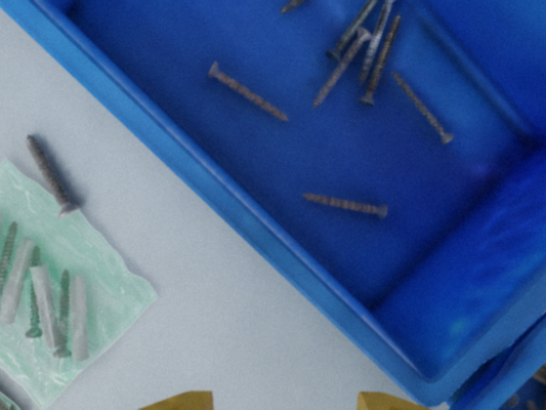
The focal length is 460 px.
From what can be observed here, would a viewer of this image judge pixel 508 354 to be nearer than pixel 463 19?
Yes

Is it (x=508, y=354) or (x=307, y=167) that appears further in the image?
(x=307, y=167)

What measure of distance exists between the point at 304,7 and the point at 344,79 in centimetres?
2.6

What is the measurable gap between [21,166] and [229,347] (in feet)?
0.31

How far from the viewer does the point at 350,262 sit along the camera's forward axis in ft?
0.53

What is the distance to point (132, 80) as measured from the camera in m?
0.14

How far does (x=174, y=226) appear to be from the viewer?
0.16m

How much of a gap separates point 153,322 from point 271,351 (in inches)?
1.73

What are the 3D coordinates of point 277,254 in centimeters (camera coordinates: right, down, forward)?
(0.1, 1.1, 10.5)

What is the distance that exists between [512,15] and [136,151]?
11.8 cm

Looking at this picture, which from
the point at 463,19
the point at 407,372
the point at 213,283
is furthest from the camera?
the point at 213,283

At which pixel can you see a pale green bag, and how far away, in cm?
(36, 268), 14.6 cm

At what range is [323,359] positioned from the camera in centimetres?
17.0

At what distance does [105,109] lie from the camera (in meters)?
0.15

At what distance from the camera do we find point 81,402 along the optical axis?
0.16m

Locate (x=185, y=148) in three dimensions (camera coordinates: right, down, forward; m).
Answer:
(-0.019, -0.012, 0.100)

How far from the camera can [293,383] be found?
17.0cm

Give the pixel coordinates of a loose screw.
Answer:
(61, 202)

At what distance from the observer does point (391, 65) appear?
0.506ft
